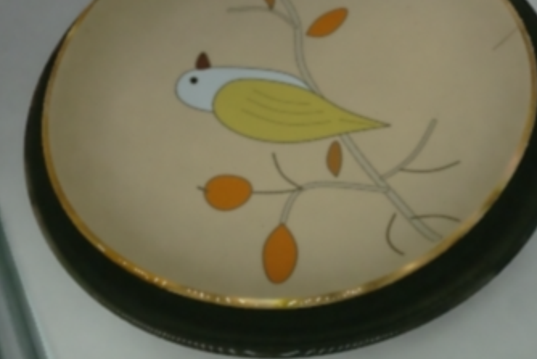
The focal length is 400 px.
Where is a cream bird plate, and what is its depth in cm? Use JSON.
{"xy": [298, 105], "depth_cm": 18.6}
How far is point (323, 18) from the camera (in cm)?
20.3
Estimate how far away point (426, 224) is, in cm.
15.0
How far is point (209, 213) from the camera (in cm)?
16.5
